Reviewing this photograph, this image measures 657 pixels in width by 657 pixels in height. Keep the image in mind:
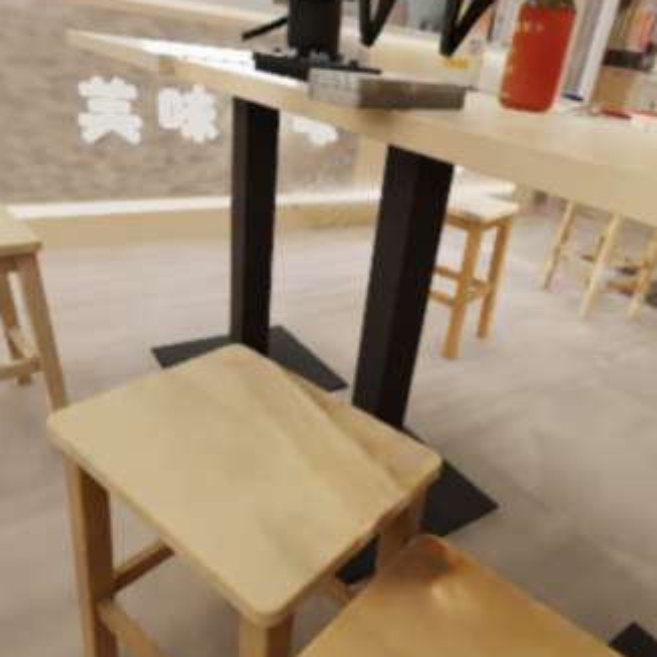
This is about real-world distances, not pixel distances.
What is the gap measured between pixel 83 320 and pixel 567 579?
1428mm

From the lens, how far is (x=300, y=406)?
59.8 cm

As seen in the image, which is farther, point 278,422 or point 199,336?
point 199,336

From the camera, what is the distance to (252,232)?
1.29 metres

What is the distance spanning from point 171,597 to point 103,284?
129.1cm

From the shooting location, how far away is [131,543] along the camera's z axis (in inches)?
37.39

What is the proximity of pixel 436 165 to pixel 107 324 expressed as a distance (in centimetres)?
118.0

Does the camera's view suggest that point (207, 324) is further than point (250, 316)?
Yes

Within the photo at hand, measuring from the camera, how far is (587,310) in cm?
205.6

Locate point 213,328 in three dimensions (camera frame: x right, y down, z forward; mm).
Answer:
(-345, 2, 1694)

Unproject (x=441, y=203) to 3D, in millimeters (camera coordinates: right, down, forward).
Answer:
(175, -191, 858)

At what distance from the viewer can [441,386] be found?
1515mm

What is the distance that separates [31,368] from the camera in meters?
1.05

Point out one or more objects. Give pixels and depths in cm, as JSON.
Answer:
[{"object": "grey power bank", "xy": [402, 91], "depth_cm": 44.9}, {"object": "red drink can", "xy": [553, 21], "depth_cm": 59.1}, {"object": "wooden stool", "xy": [475, 205], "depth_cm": 156.4}]

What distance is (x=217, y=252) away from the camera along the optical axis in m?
2.30

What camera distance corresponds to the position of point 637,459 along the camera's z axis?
1.30 m

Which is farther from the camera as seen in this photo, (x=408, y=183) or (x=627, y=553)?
(x=627, y=553)

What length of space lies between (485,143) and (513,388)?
1.28 m
